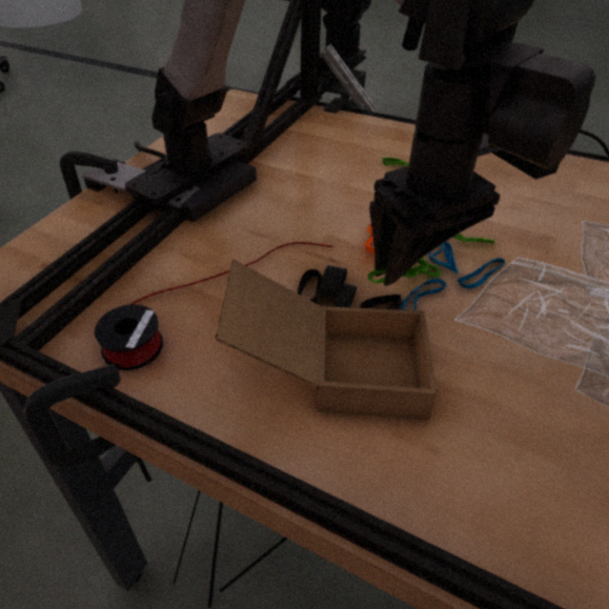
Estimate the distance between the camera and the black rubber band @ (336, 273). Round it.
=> About 62 centimetres.
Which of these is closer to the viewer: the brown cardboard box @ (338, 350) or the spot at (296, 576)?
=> Pretty sure it's the brown cardboard box @ (338, 350).
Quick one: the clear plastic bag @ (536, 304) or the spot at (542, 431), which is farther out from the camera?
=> The clear plastic bag @ (536, 304) is deeper.
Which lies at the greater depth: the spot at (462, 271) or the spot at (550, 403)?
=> The spot at (462, 271) lies farther out.
